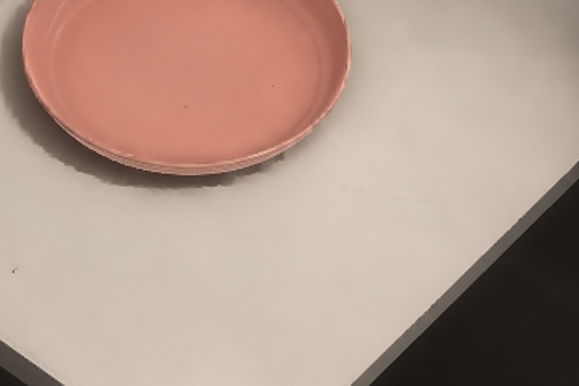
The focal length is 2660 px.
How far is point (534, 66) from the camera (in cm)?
164.2
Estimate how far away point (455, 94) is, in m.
1.625
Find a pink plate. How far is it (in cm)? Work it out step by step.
Position in the image: (246, 60)
Endpoints: (21, 53), (352, 53)
Size in the image = 352 - 21 = 331 px
True size ~ 20.1 cm
Distance = focal length * true size / size in the image = 2660 * 20.1 / 331 = 161.5 cm
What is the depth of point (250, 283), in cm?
151.9
